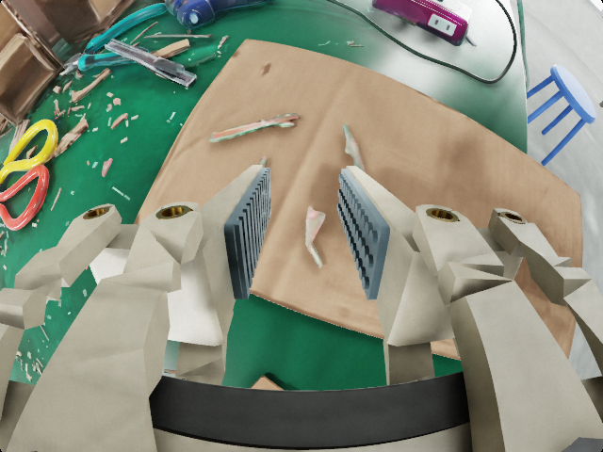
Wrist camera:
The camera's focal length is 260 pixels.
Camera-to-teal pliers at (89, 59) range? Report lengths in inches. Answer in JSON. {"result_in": 6.6}
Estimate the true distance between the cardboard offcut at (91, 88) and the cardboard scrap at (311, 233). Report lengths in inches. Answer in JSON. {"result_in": 10.3}
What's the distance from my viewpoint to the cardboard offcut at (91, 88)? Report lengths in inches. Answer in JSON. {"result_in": 6.8}
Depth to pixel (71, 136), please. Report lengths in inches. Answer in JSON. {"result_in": 6.1}
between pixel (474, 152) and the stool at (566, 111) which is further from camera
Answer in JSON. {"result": "stool at (566, 111)"}
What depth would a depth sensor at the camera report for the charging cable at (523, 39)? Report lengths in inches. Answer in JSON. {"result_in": 5.3}
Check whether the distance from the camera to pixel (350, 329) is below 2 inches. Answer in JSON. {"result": false}
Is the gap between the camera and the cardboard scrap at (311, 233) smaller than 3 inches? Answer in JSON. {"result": false}
